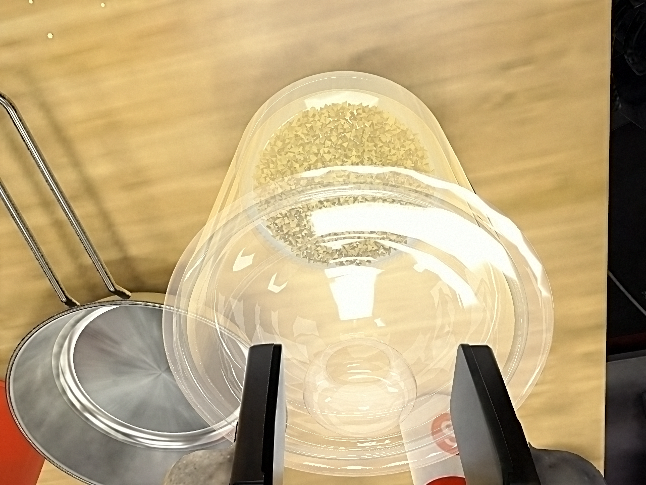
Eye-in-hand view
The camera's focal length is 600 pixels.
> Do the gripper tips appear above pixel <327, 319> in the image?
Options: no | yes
no
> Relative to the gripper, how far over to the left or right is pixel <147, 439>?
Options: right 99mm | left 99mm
left 99mm
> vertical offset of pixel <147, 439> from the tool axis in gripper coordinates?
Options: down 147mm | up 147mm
down 147mm
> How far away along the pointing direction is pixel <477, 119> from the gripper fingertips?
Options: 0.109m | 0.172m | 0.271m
0.109m
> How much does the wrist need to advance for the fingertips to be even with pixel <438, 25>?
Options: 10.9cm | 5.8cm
10.9cm
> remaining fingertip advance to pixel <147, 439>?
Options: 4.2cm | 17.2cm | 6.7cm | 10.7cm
10.7cm
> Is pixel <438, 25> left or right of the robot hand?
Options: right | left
right
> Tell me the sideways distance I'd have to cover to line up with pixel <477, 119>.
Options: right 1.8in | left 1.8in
right 1.8in
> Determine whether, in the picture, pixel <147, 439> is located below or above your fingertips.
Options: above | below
below
